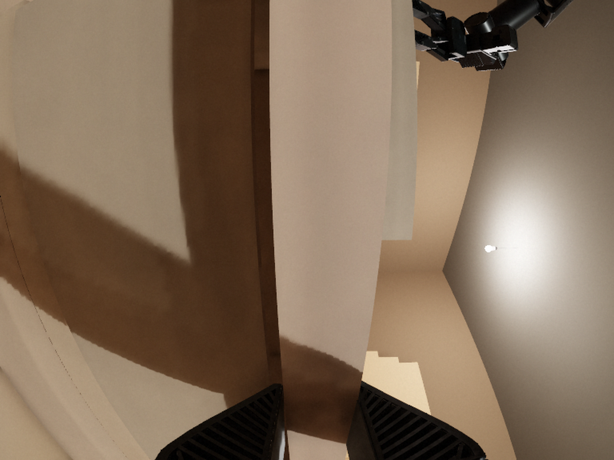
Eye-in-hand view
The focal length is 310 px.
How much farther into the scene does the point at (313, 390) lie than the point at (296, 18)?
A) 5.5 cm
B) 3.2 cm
B)
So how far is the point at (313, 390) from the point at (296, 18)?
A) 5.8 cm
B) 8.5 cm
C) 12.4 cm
B)
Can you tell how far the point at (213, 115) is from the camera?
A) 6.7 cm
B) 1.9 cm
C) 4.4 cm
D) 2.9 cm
A)
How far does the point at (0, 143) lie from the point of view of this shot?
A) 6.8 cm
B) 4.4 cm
A)
